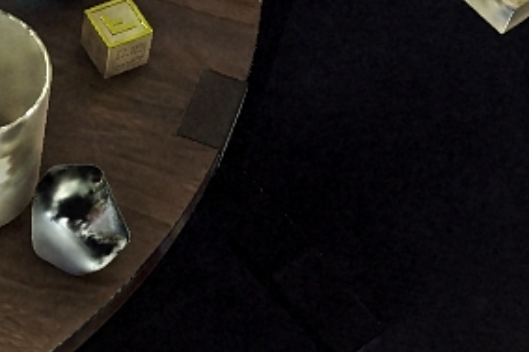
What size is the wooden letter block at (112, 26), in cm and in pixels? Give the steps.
Actual size ≈ 4.1 cm
Endpoints: (103, 3), (129, 68)
Size in pixels = √((129 - 103)² + (68 - 3)²) = 70 px
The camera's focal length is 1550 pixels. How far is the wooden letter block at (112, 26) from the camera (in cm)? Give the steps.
Distance from the camera = focal length × actual size / size in pixels = 1550 × 4.1 / 70 = 90.8 cm
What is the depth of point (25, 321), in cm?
79.9
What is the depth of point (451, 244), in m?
2.035
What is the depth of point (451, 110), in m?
2.154
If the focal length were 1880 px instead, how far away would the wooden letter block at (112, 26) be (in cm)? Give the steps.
Distance from the camera = focal length × actual size / size in pixels = 1880 × 4.1 / 70 = 110.1 cm
